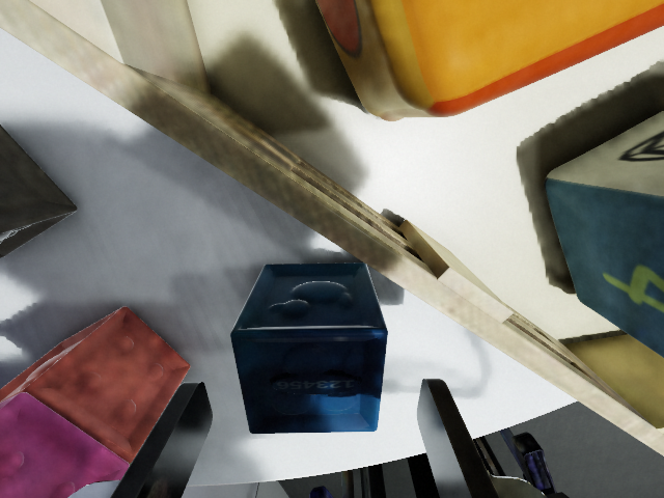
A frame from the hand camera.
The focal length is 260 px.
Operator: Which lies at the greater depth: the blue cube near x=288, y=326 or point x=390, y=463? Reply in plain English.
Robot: Point x=390, y=463 is more distant.
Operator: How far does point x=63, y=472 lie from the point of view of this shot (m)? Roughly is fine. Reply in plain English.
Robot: Its depth is about 0.10 m.
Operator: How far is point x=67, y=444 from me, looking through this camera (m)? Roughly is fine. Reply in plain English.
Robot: 0.10 m, roughly.
